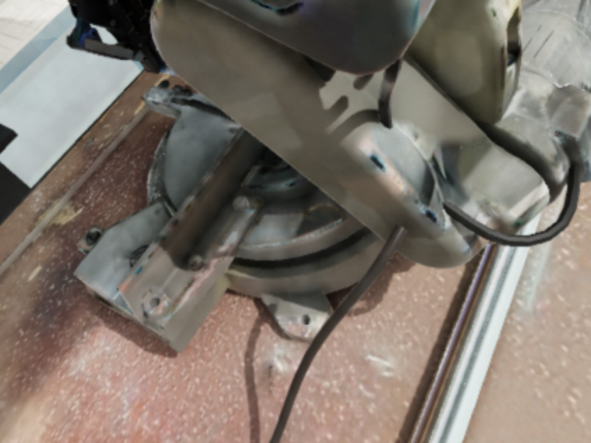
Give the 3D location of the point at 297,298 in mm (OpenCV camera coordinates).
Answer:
(1, 71, 496)

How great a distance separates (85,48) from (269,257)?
0.266m

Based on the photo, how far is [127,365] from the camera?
528 mm

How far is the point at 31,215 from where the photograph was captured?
0.682 m

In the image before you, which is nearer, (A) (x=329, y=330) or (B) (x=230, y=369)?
(A) (x=329, y=330)

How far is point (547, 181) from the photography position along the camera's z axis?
33.2 centimetres

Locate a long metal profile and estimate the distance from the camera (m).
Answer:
(484,326), 0.450 m

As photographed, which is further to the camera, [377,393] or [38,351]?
[38,351]

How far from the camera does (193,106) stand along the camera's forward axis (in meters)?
0.596

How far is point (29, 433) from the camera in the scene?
0.518 m

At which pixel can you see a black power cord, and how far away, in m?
(294, 387), 0.388 m

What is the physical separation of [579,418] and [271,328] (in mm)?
255

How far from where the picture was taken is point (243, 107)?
29.7cm

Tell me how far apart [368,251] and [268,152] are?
133 mm

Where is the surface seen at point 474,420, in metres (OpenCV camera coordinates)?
(0.137, 0.152, 0.426)

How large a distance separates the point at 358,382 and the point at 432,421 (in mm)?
66

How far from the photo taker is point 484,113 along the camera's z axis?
31.2 cm

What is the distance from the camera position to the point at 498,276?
468mm

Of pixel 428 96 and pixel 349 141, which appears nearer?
pixel 349 141
